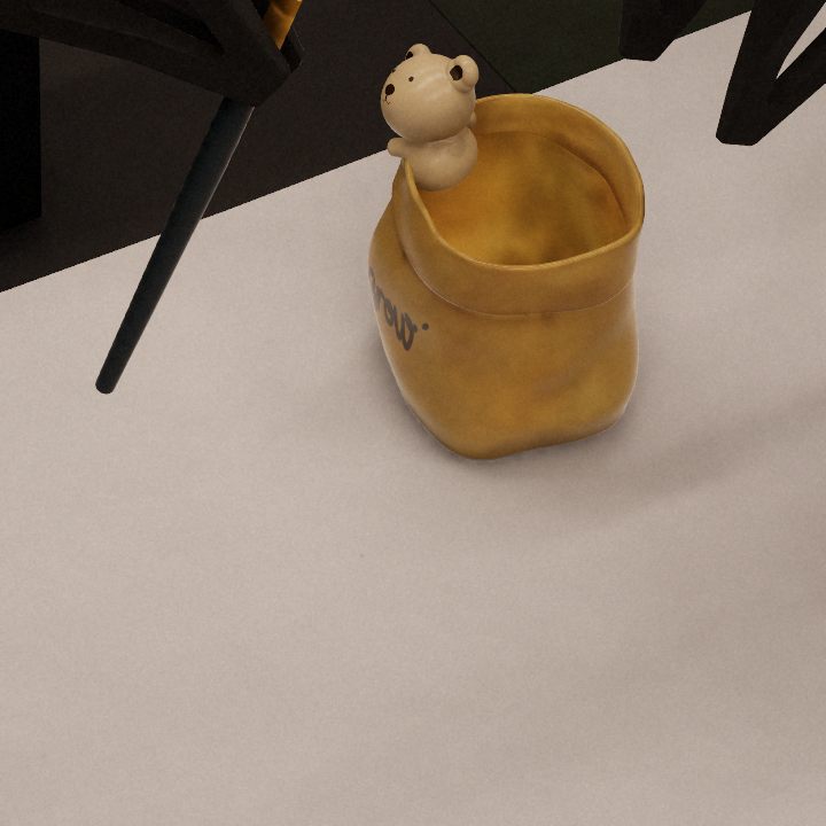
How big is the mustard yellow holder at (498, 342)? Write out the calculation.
True size ≈ 10.5 cm
Edges: (497, 458), (511, 94)
Size in pixels = √((511 − 497)² + (458 − 94)²) = 364 px
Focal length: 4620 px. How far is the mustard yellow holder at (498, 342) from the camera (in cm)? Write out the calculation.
Depth = focal length × true size ÷ size in pixels = 4620 × 10.5 ÷ 364 = 133.3 cm
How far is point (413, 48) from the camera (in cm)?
131.8
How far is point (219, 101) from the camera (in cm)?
209.7
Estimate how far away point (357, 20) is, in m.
2.138
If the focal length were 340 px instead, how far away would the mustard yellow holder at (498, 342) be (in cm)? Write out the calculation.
Depth = focal length × true size ÷ size in pixels = 340 × 10.5 ÷ 364 = 9.8 cm
